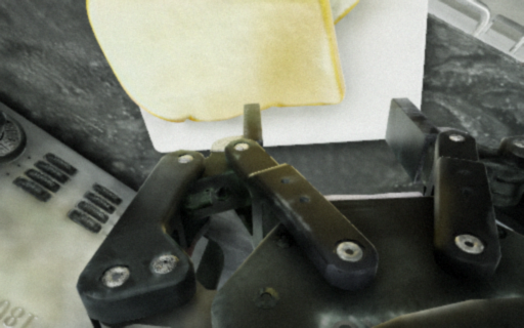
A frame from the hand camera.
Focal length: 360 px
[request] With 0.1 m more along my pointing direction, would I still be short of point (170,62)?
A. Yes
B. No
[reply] B
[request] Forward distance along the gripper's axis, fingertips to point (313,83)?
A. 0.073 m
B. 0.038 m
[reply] B
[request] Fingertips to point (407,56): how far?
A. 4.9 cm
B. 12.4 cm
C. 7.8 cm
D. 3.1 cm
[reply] C
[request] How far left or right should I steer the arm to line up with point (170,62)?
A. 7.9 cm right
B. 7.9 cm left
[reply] B
